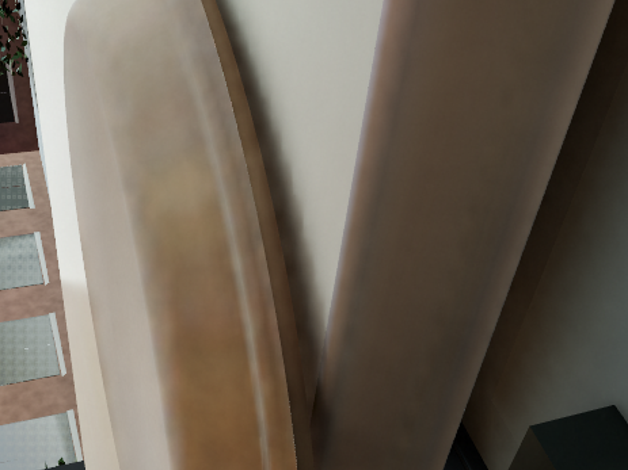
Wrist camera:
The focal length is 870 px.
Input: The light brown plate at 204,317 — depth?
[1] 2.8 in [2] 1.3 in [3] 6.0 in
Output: [3] 6.0 in
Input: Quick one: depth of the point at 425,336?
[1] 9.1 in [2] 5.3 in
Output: [2] 5.3 in
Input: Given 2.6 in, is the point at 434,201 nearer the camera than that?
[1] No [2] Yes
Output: [1] No
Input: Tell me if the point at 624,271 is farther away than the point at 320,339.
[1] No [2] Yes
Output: [2] Yes
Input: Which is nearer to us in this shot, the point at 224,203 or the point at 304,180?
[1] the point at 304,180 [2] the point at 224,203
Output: [1] the point at 304,180
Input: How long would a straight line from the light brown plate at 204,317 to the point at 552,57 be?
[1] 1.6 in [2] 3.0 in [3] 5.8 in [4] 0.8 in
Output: [2] 3.0 in
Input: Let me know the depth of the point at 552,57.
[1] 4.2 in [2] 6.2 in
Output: [1] 4.2 in
